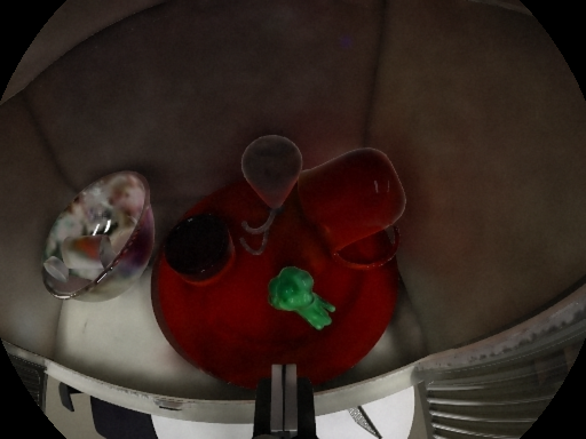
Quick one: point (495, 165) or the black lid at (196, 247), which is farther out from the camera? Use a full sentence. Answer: Seen from the camera, of the black lid at (196, 247) and point (495, 165) the further one is the black lid at (196, 247).
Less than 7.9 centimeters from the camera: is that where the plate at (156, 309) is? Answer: nope
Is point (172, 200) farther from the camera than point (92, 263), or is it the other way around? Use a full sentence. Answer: Seen from the camera, of point (172, 200) and point (92, 263) the further one is point (172, 200).
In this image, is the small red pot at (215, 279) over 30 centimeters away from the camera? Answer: nope
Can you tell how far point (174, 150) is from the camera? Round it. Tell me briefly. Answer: The distance between the lens and point (174, 150) is 23 centimeters.
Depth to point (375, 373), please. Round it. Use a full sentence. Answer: Relative to the camera, point (375, 373) sits at a depth of 15 centimeters.
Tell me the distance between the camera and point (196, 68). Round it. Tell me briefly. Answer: The depth of point (196, 68) is 16 centimeters.
